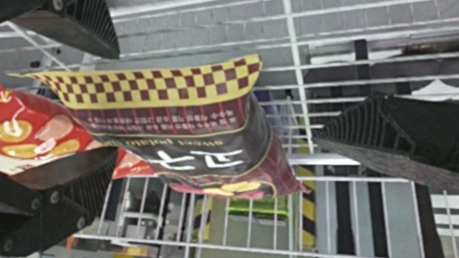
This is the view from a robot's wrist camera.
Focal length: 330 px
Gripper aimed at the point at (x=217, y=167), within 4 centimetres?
No

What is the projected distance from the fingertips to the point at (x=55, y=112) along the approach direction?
3.1 centimetres

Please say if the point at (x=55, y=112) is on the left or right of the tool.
Left

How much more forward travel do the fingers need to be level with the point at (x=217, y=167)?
2.1 centimetres

